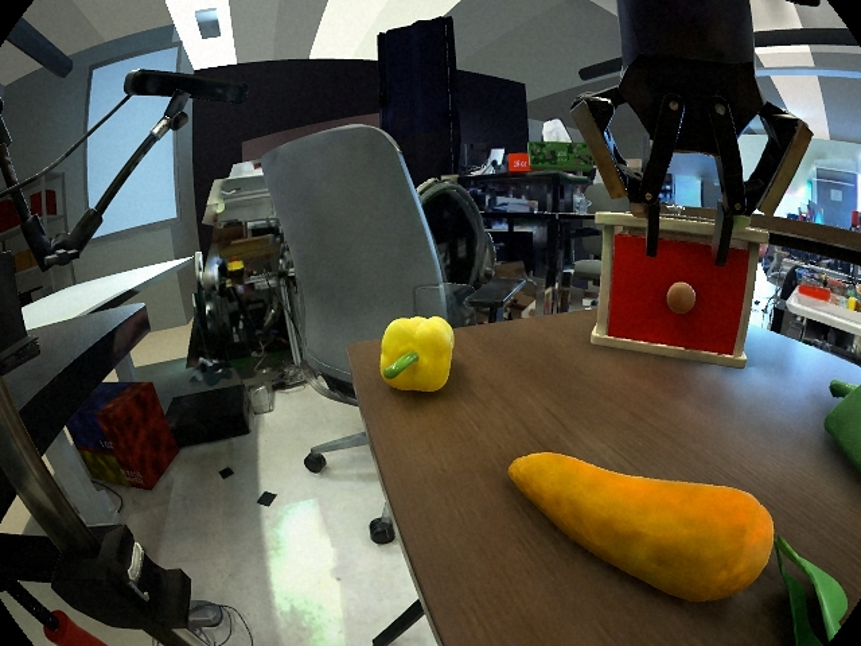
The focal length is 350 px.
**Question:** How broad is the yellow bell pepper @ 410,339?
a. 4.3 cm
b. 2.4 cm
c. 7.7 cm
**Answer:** a

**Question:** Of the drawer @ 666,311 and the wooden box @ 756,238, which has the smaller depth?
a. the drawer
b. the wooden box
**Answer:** b

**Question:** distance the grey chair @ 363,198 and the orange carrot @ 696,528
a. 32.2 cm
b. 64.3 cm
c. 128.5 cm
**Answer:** b

